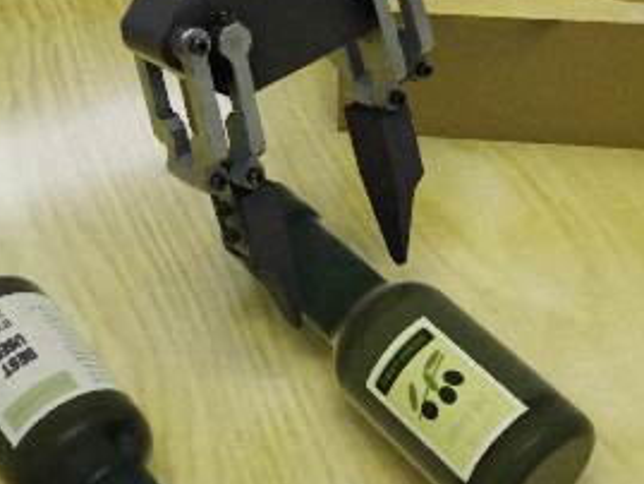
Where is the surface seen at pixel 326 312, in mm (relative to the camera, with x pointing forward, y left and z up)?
(445, -2, -23)

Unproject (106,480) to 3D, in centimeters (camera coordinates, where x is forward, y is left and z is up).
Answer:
(39.2, 6.3, -6.9)

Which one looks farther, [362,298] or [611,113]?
[611,113]

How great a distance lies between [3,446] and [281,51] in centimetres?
14.4

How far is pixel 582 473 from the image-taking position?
0.424m

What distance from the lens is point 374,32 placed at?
0.414 metres

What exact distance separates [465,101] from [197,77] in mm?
183

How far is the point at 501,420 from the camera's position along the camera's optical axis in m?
0.397

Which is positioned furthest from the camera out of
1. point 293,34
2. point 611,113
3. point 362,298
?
point 611,113

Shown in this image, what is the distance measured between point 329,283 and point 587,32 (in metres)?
0.146

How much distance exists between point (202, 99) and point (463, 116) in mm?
185

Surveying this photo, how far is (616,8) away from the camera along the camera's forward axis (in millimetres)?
505

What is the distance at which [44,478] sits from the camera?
1.288 ft

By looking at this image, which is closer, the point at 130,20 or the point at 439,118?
the point at 130,20

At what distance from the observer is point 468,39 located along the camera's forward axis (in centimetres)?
51.1

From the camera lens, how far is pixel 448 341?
16.37 inches

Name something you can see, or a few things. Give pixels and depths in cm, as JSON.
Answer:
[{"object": "dark green oil bottle", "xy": [480, 401], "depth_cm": 40.2}]

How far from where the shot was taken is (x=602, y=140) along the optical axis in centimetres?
54.2
